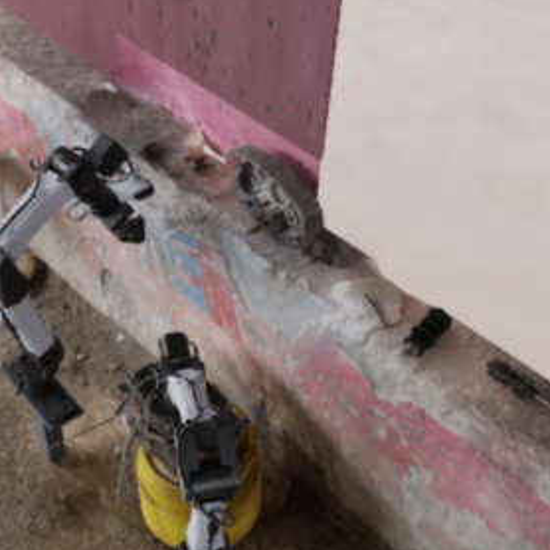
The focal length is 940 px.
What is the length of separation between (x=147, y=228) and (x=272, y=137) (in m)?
0.381

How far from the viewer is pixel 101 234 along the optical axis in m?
2.330

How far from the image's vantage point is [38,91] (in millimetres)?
2267

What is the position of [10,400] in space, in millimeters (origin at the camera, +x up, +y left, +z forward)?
(-316, 660, 2349)

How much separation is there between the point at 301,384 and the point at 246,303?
211 millimetres

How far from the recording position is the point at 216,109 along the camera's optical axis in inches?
81.45

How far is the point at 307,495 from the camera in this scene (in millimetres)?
2184

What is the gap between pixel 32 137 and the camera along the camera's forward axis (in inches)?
92.23

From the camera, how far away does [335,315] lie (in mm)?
1824

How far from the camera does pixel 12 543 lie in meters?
2.064

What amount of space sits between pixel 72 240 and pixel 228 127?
0.622 metres

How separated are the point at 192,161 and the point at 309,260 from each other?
0.411 metres

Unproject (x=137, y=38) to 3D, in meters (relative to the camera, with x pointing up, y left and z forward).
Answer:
(0.534, 0.311, 2.150)

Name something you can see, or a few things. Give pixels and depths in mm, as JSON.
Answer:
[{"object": "crankcase", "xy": [295, 216], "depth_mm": 1901}]

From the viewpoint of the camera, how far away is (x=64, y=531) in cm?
209.4
